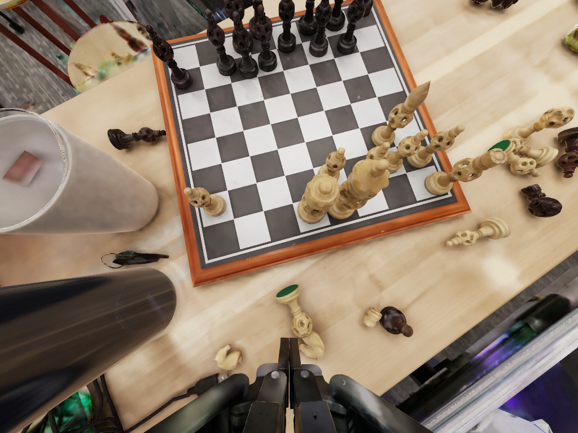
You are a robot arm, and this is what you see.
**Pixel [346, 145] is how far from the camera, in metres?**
0.254 metres.

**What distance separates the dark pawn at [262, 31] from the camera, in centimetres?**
Estimated at 22.5 centimetres.

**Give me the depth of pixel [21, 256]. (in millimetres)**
Roughly 254 millimetres from the viewpoint.

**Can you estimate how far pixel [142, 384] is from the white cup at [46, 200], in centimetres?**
Around 24.2 centimetres.

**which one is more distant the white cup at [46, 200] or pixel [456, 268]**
Farther: pixel [456, 268]

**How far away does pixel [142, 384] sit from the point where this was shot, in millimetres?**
228 millimetres from the camera.

